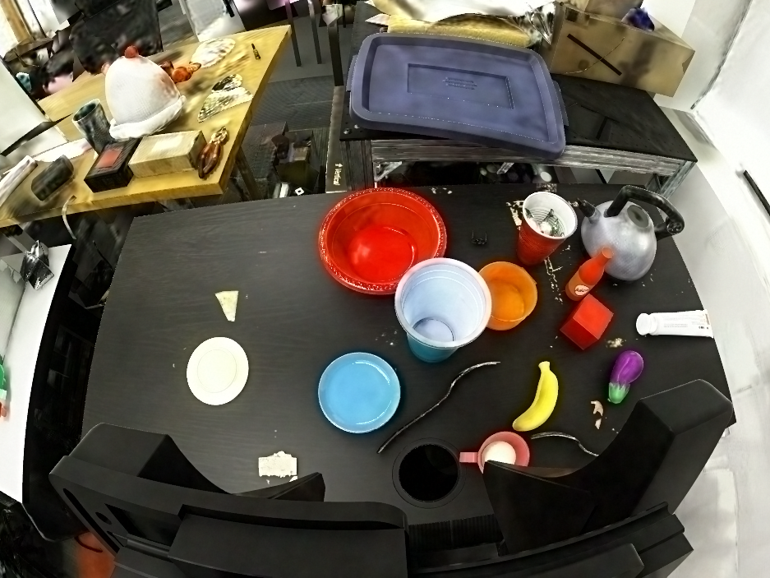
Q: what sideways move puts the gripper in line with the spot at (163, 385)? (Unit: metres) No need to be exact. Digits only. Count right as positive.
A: -0.32
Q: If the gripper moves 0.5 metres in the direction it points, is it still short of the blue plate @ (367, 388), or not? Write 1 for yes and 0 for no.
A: 0
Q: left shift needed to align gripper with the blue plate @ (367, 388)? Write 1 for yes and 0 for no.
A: 1
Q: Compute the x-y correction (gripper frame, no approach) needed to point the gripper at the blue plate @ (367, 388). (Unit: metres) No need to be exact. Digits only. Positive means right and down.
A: (-0.03, 0.13)
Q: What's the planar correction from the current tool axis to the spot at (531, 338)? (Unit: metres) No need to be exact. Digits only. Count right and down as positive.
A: (0.19, 0.10)
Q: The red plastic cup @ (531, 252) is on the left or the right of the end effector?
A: right
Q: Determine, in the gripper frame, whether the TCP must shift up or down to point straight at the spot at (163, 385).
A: down
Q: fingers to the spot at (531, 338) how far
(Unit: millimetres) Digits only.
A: 362
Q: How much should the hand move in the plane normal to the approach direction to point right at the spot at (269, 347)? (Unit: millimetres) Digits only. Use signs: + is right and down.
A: (-157, 107)
